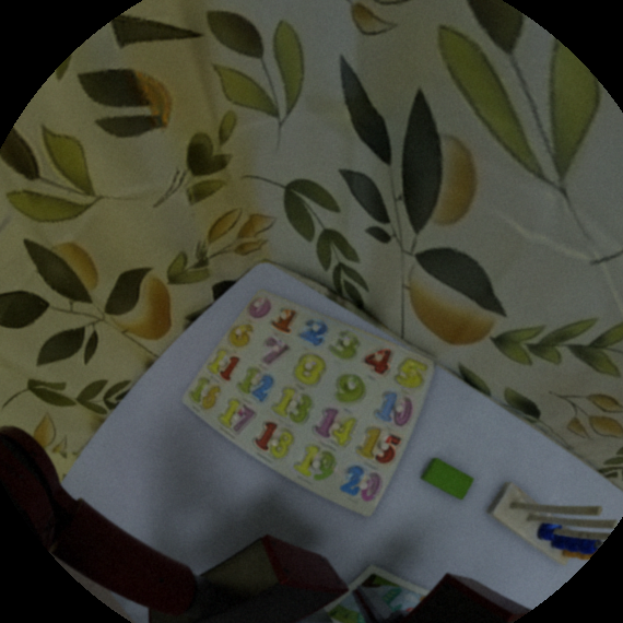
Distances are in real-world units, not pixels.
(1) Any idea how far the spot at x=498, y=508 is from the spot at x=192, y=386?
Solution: 0.434 m
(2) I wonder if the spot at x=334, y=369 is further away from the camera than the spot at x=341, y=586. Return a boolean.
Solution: True
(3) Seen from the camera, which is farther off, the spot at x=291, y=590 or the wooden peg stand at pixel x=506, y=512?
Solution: The wooden peg stand at pixel x=506, y=512
